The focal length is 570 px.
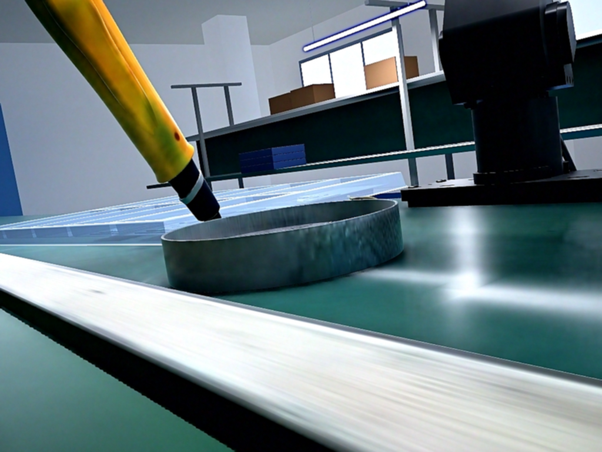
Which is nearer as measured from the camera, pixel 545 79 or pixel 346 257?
pixel 346 257

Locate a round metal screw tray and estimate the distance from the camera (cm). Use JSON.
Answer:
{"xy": [233, 245], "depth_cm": 25.4}

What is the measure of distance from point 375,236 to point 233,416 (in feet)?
0.513

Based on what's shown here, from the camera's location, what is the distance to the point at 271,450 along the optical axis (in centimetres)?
11.6

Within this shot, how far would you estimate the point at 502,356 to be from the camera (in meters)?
0.141

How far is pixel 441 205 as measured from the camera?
0.472 meters

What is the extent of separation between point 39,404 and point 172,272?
0.392ft

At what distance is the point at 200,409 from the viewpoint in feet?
0.459

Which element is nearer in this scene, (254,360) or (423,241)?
(254,360)

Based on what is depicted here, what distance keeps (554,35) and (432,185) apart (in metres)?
0.158

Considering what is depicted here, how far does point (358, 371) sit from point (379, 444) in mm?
34

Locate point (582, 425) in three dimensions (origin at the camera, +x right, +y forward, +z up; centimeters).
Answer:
(4.6, 9.4, -3.3)

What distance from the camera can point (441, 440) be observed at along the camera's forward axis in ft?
0.314

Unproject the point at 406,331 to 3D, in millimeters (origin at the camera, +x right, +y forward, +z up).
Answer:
(32, 171, -31)

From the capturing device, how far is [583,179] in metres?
0.375

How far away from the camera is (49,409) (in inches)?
6.42

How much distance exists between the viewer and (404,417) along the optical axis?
0.106 metres

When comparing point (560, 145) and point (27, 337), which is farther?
point (560, 145)
